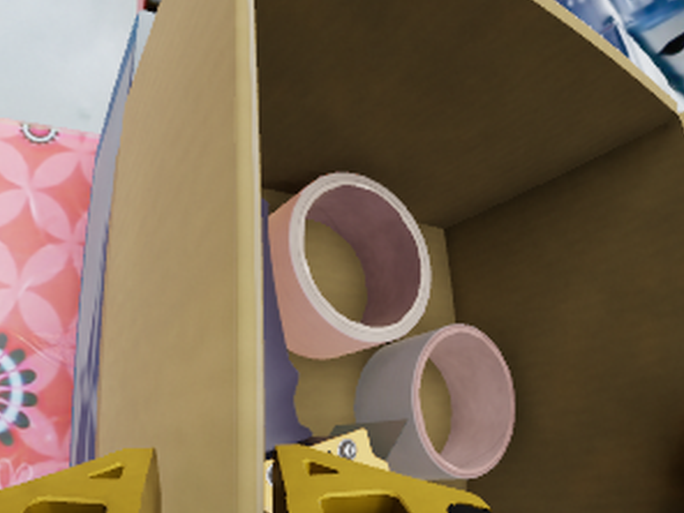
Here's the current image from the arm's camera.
For this photo, is the spot at pixel <197, 93> or the thin pink tape roll at <380, 387> closer to the camera?
(a) the spot at pixel <197, 93>
(b) the thin pink tape roll at <380, 387>

a

Estimate depth: the spot at pixel <481, 320>.
(a) 0.36 meters
(b) 0.59 meters

a

Is the spot at pixel <530, 511> or is the spot at pixel <562, 84> the farther one from the camera?
(a) the spot at pixel <530, 511>
(b) the spot at pixel <562, 84>

a

At what distance from the camera does the spot at pixel <599, 128> appear?
(a) 0.41 meters
(b) 0.28 meters

b

Who's closer to the camera, the spot at pixel <440, 183> or the spot at pixel <234, 160>?
(a) the spot at pixel <440, 183>
(b) the spot at pixel <234, 160>

b

